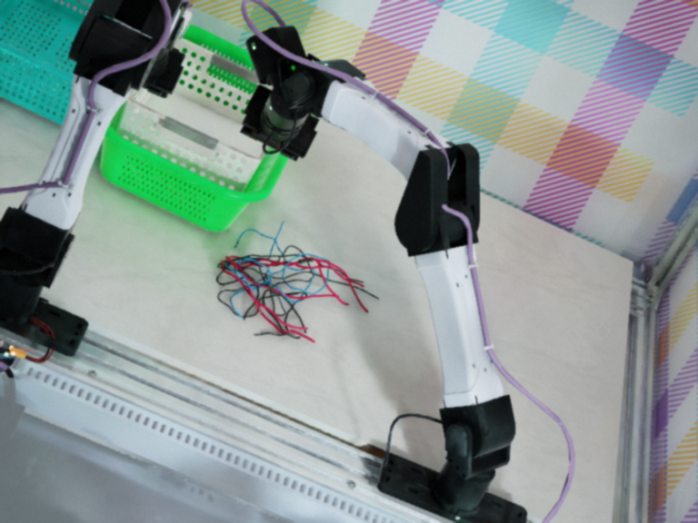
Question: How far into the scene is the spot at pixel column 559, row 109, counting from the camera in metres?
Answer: 3.03 meters

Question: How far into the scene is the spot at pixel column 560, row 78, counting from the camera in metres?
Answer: 3.00 meters

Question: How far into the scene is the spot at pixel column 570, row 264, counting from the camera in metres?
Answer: 3.04 meters

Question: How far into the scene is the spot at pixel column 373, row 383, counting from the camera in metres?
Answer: 2.61 meters

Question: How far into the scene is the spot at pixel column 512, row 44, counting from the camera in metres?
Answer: 2.98 meters

